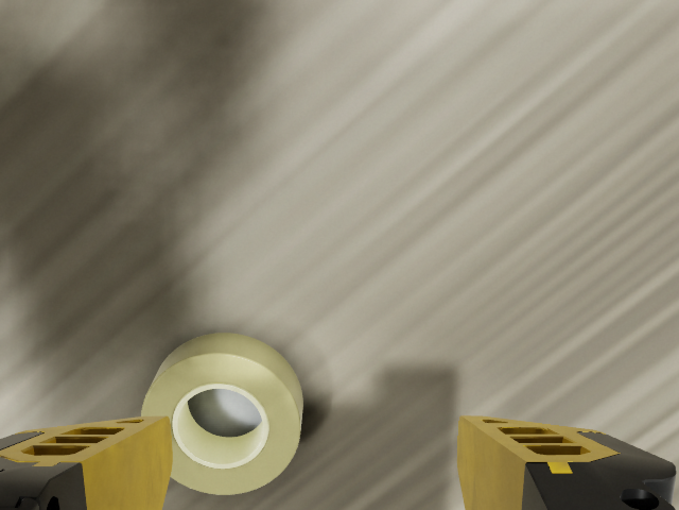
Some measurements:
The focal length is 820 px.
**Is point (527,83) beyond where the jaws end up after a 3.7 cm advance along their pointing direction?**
Yep

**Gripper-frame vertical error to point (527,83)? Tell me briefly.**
Shift 7.8 cm up to line up.

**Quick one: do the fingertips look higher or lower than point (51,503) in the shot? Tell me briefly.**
In the shot, the fingertips appear higher than point (51,503).

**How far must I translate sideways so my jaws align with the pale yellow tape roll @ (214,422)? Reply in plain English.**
Roughly 3.9 cm to the left for the pale yellow tape roll @ (214,422).

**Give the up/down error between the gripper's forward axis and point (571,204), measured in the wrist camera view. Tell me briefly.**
It's 3.8 cm up.

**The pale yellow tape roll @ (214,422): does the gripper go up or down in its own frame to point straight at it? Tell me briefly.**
It's down in the gripper's frame.

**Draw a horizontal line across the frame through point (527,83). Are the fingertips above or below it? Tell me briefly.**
The fingertips appear below point (527,83) in the frame.

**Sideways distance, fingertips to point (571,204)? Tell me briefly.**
Something like 8.4 cm to the right.

